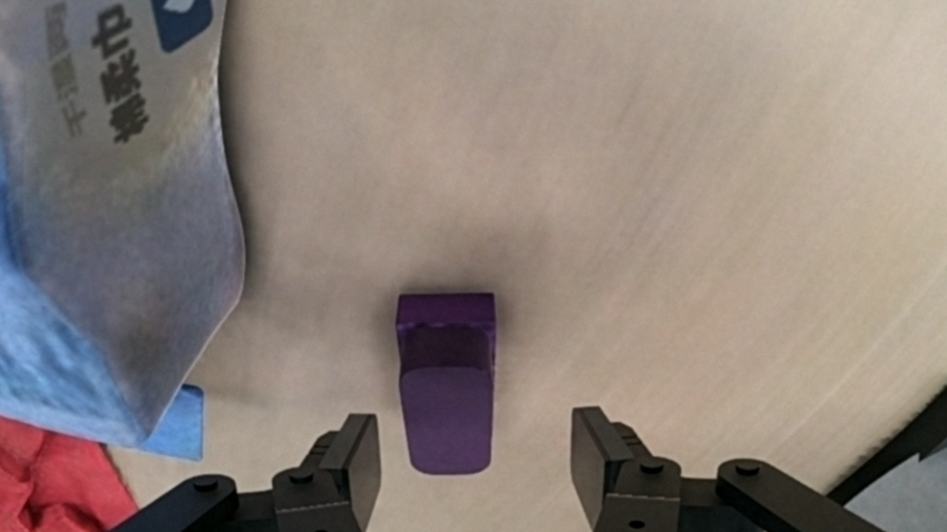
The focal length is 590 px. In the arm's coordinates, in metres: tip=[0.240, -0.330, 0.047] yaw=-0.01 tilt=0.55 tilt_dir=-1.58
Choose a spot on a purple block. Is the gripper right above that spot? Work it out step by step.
Purple block: pixel (445, 346)
Going straight down, the gripper lands at: (472, 372)
Offset right in the picture ≈ -0.009 m
Offset up in the picture ≈ 0.003 m
Picture right, in the arm's axes = (cos(yaw), sin(yaw)) = (cos(-0.01), sin(-0.01)) = (1.000, -0.010)
Picture up, in the arm's axes = (-sin(yaw), cos(yaw)) = (0.010, 1.000)
Move = offset right × picture right + offset up × picture up = -0.009 × (1.000, -0.010) + 0.003 × (0.010, 1.000) = (-0.009, 0.003) m
New position = tip + move = (0.240, -0.330) + (-0.009, 0.003) = (0.231, -0.327) m
Distance to move = √((-0.009)² + 0.003²) = 0.009 m
Lined up (within 0.02 m)? 0.009 < 0.02, so yes
